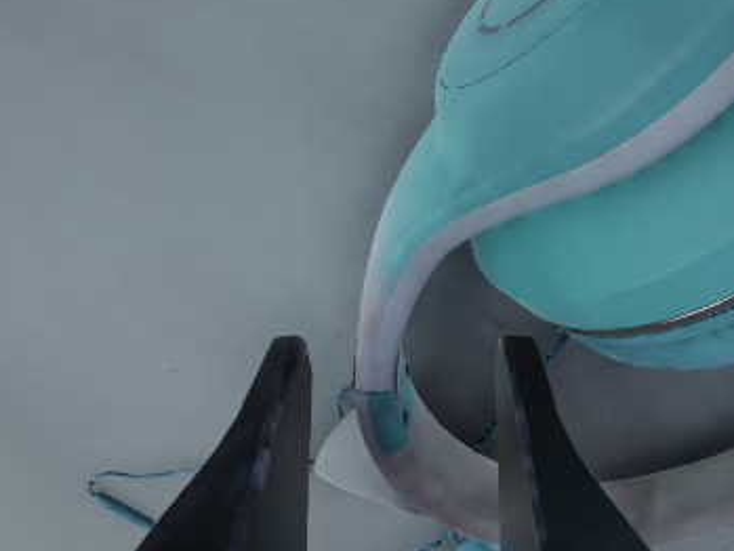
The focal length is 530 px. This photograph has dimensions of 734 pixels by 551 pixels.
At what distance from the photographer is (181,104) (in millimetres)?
118

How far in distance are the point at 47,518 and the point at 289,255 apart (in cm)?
20.7

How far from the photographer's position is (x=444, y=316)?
14.3 centimetres

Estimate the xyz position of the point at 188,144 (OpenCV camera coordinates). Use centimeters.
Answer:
(-4.4, -3.1, 12.3)

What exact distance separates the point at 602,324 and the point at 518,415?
0.102 feet

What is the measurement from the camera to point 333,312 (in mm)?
144

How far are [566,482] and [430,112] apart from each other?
0.08 m

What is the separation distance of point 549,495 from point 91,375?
0.493ft

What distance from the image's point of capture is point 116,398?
0.17m

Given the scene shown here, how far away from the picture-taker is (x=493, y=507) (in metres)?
0.14

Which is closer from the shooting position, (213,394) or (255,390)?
(255,390)

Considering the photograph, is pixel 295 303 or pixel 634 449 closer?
pixel 295 303

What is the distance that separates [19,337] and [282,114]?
12.3cm

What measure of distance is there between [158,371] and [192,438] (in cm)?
3.0

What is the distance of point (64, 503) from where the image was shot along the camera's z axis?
0.681 feet

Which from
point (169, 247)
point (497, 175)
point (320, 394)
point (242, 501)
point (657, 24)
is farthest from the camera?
point (320, 394)

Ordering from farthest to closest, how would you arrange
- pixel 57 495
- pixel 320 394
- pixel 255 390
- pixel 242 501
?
1. pixel 57 495
2. pixel 320 394
3. pixel 255 390
4. pixel 242 501

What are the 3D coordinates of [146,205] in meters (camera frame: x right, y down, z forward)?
(-0.058, -0.018, 0.132)

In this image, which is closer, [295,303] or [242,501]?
[242,501]

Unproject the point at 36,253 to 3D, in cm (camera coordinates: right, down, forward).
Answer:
(-10.0, -0.6, 14.1)

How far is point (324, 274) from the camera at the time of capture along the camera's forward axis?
0.455ft

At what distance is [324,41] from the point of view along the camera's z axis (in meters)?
0.11

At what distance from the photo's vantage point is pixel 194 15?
0.353ft
